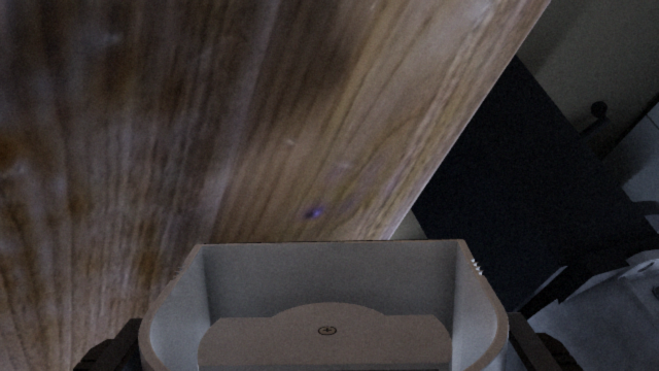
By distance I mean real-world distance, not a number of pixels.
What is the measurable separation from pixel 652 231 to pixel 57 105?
1.900ft

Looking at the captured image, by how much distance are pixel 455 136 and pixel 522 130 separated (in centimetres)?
39.0

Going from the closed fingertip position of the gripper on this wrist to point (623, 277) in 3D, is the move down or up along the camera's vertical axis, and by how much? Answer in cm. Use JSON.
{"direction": "down", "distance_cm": 4.1}

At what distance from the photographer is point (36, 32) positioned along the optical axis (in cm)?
15.4

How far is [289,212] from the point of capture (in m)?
0.27

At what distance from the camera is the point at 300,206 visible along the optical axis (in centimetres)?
27.2

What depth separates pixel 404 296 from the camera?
18.4cm

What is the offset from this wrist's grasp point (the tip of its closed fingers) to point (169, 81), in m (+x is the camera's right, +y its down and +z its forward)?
(-0.047, -0.071, 0.031)

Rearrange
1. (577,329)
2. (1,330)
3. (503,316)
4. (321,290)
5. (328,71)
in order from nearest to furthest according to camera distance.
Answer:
(503,316) → (321,290) → (328,71) → (1,330) → (577,329)

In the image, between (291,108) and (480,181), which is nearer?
(291,108)

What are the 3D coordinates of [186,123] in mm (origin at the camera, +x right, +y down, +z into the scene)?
(-47, -20, 201)

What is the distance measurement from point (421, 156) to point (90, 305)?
0.16 meters

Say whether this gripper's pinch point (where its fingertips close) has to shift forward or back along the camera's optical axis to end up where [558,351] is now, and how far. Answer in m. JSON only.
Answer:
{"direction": "back", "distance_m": 0.021}

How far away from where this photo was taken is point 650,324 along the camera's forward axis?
51.9 cm

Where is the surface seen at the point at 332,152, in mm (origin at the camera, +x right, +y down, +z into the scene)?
(1, -13, 248)

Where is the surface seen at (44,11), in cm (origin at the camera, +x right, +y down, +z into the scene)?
(-7.0, -4.2, 15.0)

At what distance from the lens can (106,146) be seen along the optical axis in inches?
7.70

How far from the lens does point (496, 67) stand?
245mm

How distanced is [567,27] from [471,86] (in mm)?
1731

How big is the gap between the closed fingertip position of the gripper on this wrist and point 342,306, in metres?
0.01

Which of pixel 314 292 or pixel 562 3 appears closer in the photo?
pixel 314 292

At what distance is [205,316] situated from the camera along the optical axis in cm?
18.1

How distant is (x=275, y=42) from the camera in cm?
18.8

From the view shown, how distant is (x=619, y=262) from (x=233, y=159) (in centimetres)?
42.6

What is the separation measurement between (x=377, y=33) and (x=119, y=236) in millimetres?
124

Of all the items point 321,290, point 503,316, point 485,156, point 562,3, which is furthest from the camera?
point 562,3

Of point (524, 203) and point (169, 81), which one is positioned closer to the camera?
point (169, 81)
